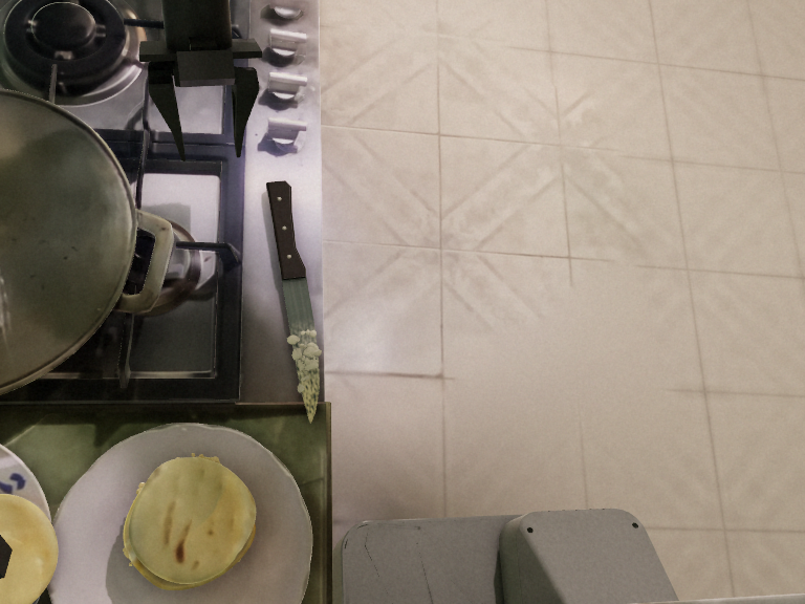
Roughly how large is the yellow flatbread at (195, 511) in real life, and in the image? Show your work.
Physical size ≈ 10.1 cm
Edge pixels: (162, 578), (220, 464)
Size in pixels = √((220 - 162)² + (578 - 464)²) = 128 px
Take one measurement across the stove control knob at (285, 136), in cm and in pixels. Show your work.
Physical size ≈ 4.0 cm
Edge pixels: (267, 135), (305, 138)
Size in pixels = √((305 - 267)² + (138 - 135)²) = 38 px
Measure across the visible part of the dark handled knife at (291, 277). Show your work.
Physical size ≈ 24.3 cm
Edge pixels: (274, 181), (316, 409)
Size in pixels = √((316 - 274)² + (409 - 181)²) = 232 px
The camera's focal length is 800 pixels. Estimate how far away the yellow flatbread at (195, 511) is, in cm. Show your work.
Depth = focal length · physical size / size in pixels = 800 · 10.1 / 128 = 63.1 cm
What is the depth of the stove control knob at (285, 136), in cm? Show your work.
Depth = focal length · physical size / size in pixels = 800 · 4.0 / 38 = 84.2 cm
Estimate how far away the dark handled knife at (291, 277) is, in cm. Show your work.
Depth = focal length · physical size / size in pixels = 800 · 24.3 / 232 = 83.8 cm
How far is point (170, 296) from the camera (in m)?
0.783
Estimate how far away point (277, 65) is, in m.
0.905
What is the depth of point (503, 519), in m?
1.407
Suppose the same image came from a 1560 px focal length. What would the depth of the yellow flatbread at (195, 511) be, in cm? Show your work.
Depth = focal length · physical size / size in pixels = 1560 · 10.1 / 128 = 123.1 cm
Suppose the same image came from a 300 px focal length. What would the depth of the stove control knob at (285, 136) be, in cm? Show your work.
Depth = focal length · physical size / size in pixels = 300 · 4.0 / 38 = 31.6 cm
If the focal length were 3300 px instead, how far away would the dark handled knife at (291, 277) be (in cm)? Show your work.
Depth = focal length · physical size / size in pixels = 3300 · 24.3 / 232 = 345.6 cm
